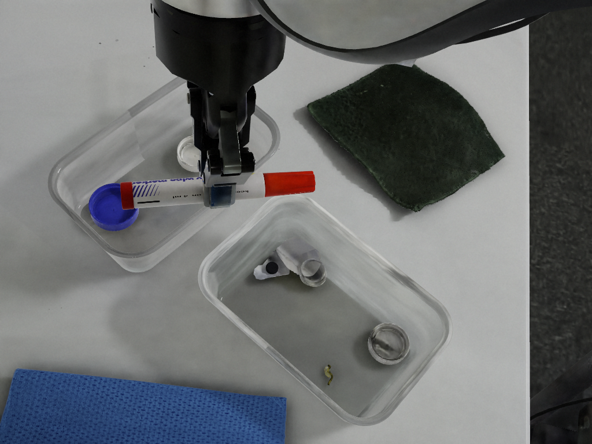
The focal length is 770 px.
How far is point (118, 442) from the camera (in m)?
0.525
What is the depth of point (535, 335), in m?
1.615
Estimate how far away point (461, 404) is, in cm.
58.5
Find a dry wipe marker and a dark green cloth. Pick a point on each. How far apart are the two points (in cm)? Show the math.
Dry wipe marker: at (191, 193), depth ~ 52.7 cm
Dark green cloth: at (412, 131), depth ~ 68.3 cm
Difference in the image plane ~ 18.6 cm
Depth difference = 68.3 - 52.7 = 15.6 cm
Total distance = sqrt(difference in the image plane**2 + depth difference**2) = sqrt(18.6**2 + 15.6**2) = 24.3 cm
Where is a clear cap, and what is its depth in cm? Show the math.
Location: (382, 337)
Opposite edges: (373, 328), (403, 358)
Size in the image = sqrt((403 - 373)**2 + (358 - 328)**2) = 42 px
Actual size ~ 3.2 cm
Depth = focal length * actual size / size in the image = 770 * 3.2 / 42 = 58.7 cm
